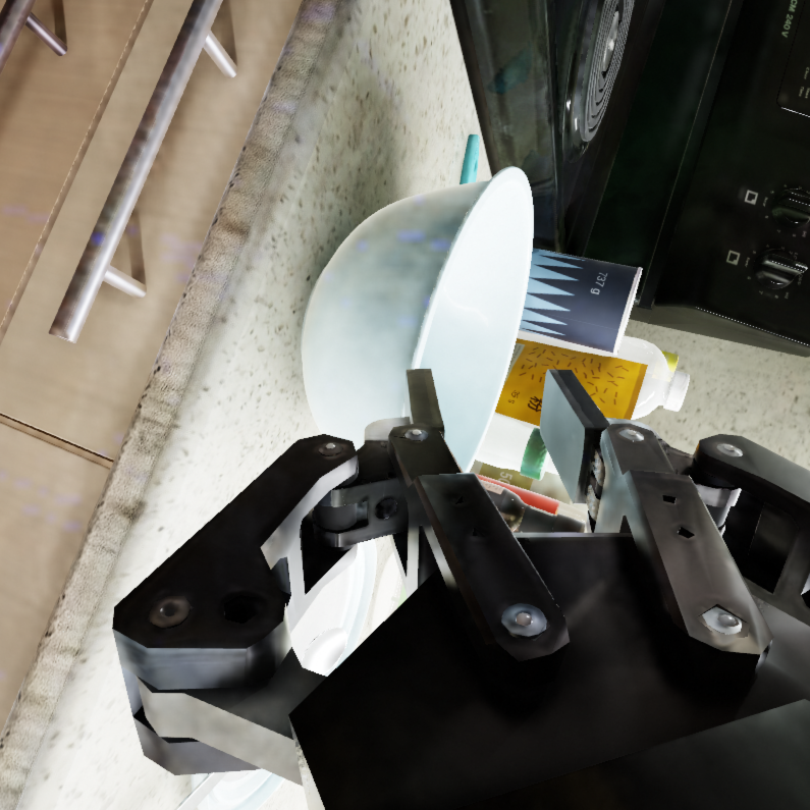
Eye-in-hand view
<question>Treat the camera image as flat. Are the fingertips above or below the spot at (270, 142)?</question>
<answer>below</answer>
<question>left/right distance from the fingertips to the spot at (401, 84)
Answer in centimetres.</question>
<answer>left 1.9</answer>
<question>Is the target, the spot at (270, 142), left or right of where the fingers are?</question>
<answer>left</answer>
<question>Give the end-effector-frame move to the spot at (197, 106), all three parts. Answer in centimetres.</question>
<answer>left 13.2, up 7.9, forward 20.5</answer>
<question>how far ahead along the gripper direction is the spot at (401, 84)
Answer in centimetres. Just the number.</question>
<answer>20.3</answer>
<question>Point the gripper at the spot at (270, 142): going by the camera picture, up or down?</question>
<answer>up</answer>
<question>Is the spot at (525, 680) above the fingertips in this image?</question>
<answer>no</answer>
